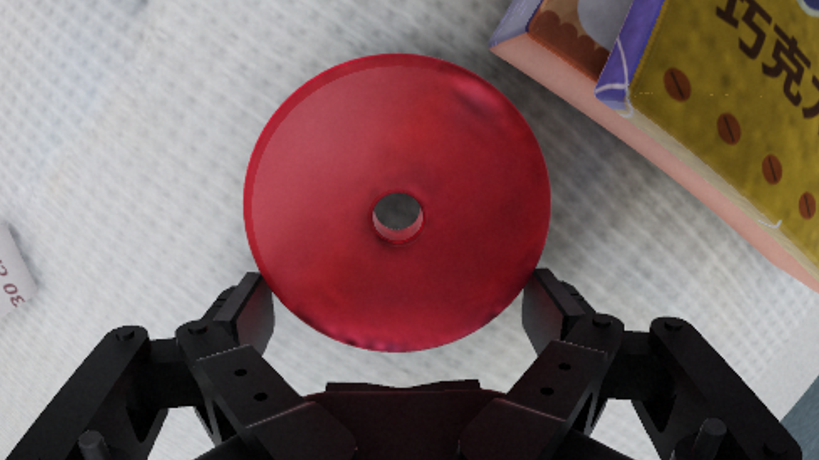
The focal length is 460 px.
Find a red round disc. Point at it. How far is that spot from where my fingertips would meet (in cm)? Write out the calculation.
Where the fingertips would meet: at (398, 292), depth ~ 15.3 cm
Red round disc: at (328, 143), depth ~ 12.8 cm
Forward = object depth - fingertip depth = 12.8 - 15.3 = -2.5 cm
Right of the fingertips ~ -2.0 cm
Down from the fingertips ~ -4.8 cm
Total distance = sqrt(forward**2 + right**2 + down**2) = sqrt((-2.5)**2 + (-2.0)**2 + (-4.8)**2) = 5.8 cm
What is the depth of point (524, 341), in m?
0.189
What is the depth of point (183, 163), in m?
0.174
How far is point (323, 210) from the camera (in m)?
0.132
